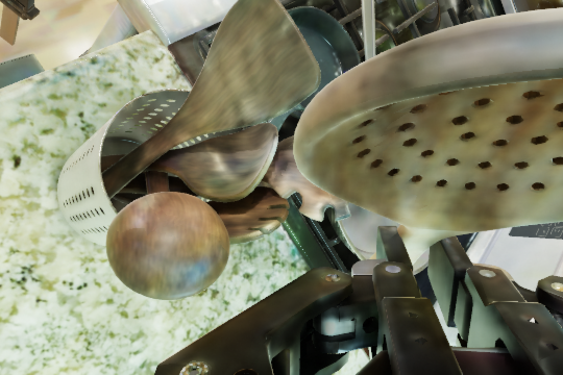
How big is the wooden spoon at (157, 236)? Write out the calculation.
Actual span ≈ 7.4 cm
Opposite edges: (120, 211), (217, 278)
Span in pixels = √((217 − 120)² + (278 − 211)²) = 118 px
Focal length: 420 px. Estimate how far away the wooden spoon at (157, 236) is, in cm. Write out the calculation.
Distance = focal length × actual span / span in pixels = 420 × 7.4 / 118 = 26.3 cm
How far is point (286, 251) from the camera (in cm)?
57.6
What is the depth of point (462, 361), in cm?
8.9
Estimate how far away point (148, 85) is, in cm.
48.0
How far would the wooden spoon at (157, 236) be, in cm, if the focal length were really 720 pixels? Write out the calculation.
Distance = focal length × actual span / span in pixels = 720 × 7.4 / 118 = 45.2 cm
